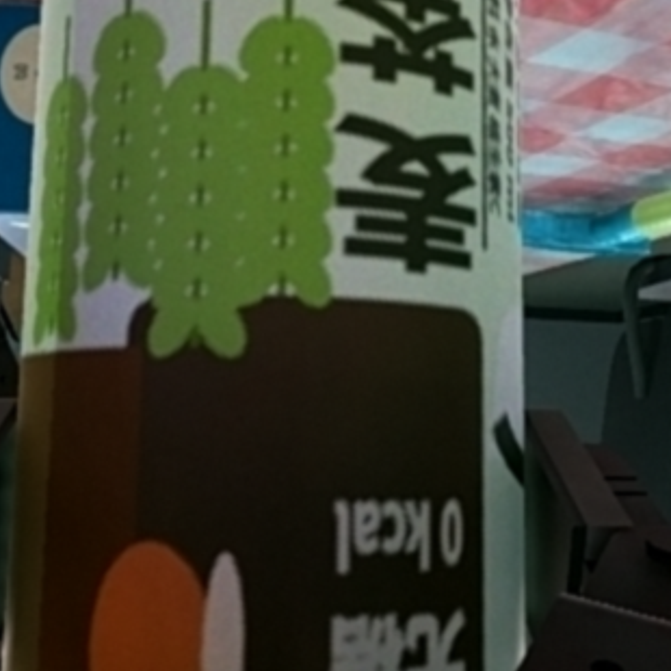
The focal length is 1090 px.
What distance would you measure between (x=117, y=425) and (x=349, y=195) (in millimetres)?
35

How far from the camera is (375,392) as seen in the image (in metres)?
0.12

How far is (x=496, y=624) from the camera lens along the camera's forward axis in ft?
0.41

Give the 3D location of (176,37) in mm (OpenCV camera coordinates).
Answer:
(-18, -33, 118)

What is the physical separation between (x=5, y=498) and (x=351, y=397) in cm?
4.9

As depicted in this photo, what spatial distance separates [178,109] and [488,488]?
0.179 ft

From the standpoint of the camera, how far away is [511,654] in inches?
5.04

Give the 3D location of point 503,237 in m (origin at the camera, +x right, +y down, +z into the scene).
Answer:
(0.020, -0.012, 0.131)

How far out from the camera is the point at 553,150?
1.456 feet

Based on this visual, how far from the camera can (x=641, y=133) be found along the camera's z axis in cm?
41.8

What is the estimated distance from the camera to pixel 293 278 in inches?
4.51

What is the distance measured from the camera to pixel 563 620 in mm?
89

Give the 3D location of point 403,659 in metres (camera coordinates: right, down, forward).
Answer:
(0.007, 0.033, 0.114)

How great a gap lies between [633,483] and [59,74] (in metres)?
0.09

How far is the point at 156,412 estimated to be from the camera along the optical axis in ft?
0.38

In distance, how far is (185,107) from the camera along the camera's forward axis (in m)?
0.12
